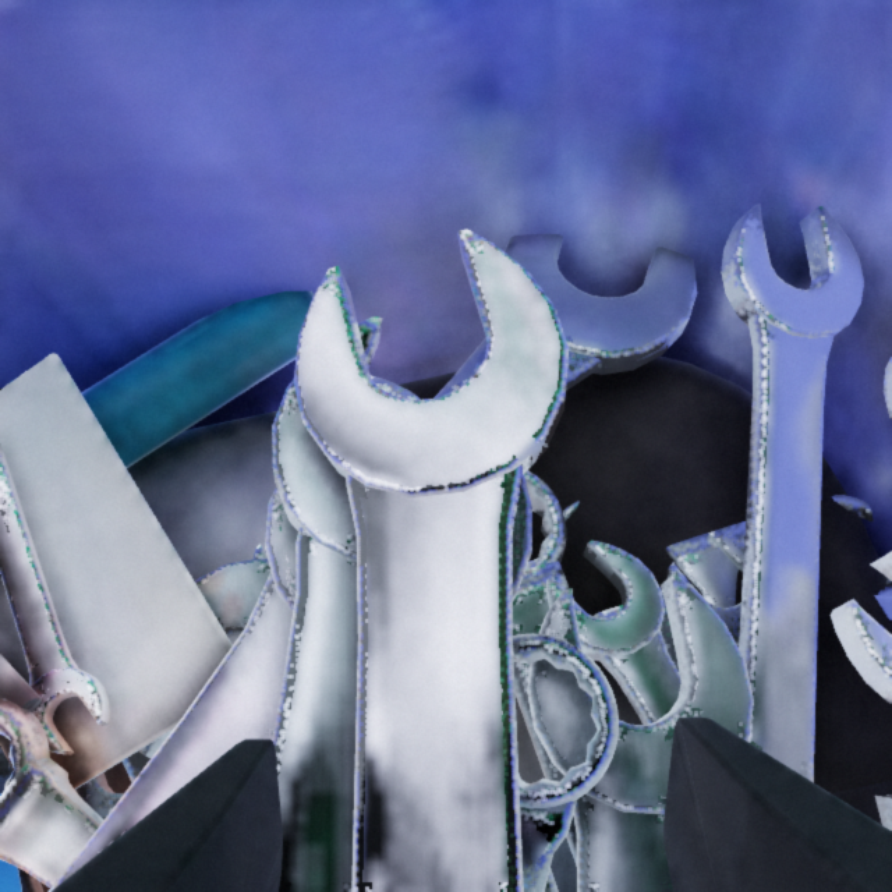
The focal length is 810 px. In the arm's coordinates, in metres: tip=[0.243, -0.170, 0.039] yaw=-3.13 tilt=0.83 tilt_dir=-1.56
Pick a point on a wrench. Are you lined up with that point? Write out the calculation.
Wrench: at (446, 509)
Going straight down, the gripper lands at: (469, 790)
Error right in the picture ~ -0.002 m
Error up in the picture ~ 0.029 m
Picture right, in the arm's axes = (cos(yaw), sin(yaw)) = (cos(-3.13), sin(-3.13)) = (-1.000, -0.012)
Picture up, in the arm's axes = (-sin(yaw), cos(yaw)) = (0.012, -1.000)
Move = error right * picture right + error up * picture up = -0.002 * (-1.000, -0.012) + 0.029 * (0.012, -1.000) = (0.002, -0.029) m
Goal = tip + move = (0.243, -0.170) + (0.002, -0.029) = (0.245, -0.199) m
Length of the move = sqrt(0.002**2 + (-0.029)**2) = 0.029 m
Lined up (within 0.02 m)? 0.029 >= 0.02, so no
